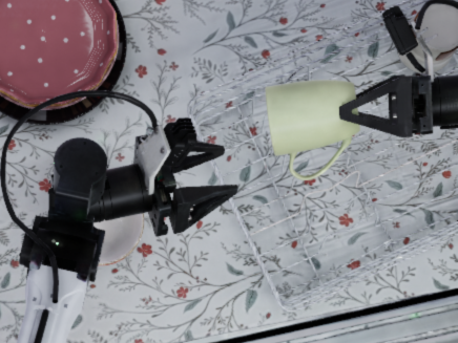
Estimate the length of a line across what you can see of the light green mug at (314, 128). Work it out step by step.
True size ≈ 11.4 cm
Endpoints: (308, 80), (320, 175)
Size in pixels = √((320 - 308)² + (175 - 80)²) = 96 px
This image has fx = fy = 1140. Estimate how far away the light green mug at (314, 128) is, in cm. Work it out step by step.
Depth = focal length · true size / size in pixels = 1140 · 11.4 / 96 = 135.4 cm
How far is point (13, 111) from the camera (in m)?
1.554
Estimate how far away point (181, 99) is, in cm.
158.0
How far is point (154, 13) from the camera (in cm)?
158.8
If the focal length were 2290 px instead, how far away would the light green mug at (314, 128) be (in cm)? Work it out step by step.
Depth = focal length · true size / size in pixels = 2290 · 11.4 / 96 = 271.9 cm
